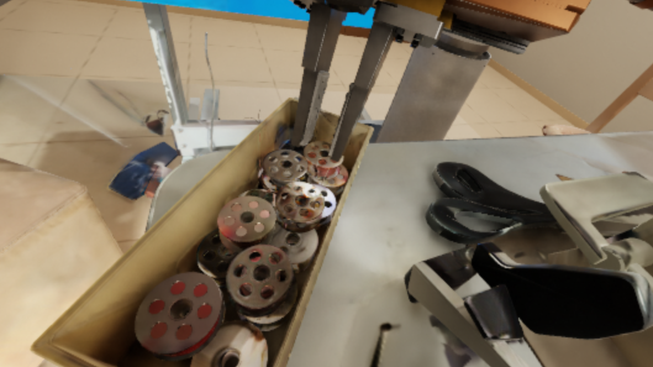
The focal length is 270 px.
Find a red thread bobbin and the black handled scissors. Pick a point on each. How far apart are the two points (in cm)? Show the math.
Red thread bobbin: at (177, 293), depth: about 9.7 cm
Black handled scissors: at (465, 202), depth: about 18.8 cm
Difference in the image plane: about 15.0 cm
Depth difference = 18.8 - 9.7 = 9.1 cm
Straight-line distance = sqrt(difference in the image plane^2 + depth difference^2) = sqrt(15.0^2 + 9.1^2) = 17.5 cm
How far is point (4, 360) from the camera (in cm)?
53.1
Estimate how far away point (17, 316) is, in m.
0.528
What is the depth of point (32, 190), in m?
0.521
